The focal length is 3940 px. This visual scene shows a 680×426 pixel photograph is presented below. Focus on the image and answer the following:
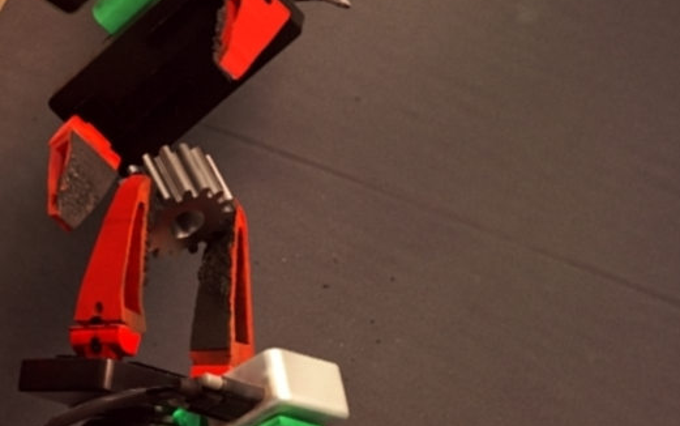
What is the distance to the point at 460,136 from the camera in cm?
189.6

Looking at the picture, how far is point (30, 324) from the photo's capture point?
1.82 metres

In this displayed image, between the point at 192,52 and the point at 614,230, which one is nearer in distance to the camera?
the point at 192,52

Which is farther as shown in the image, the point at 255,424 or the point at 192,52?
the point at 192,52

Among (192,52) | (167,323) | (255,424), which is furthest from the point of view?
(167,323)

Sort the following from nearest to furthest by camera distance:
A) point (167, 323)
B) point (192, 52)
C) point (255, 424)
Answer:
point (255, 424), point (192, 52), point (167, 323)

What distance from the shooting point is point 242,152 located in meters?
1.88

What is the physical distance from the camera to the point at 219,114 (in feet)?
6.21

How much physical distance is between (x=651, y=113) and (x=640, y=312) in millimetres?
114

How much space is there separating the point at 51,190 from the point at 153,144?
0.214 feet

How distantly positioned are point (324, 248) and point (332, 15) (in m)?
0.14

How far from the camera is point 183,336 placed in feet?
5.98

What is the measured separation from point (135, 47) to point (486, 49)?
31.0cm

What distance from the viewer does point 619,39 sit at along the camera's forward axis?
6.346 feet

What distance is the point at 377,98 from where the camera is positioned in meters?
1.90

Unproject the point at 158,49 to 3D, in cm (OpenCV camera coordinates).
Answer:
(-7.6, -6.9, 165.7)

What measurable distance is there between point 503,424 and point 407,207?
0.407 feet

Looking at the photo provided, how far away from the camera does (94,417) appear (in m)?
1.56

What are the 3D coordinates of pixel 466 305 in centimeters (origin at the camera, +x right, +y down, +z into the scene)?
(5.9, 4.3, 184.4)

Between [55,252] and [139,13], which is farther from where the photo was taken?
[55,252]

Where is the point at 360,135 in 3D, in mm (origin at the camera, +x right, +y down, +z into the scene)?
(10, -37, 1892)

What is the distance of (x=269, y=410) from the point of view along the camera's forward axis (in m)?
1.51

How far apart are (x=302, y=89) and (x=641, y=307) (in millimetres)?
198
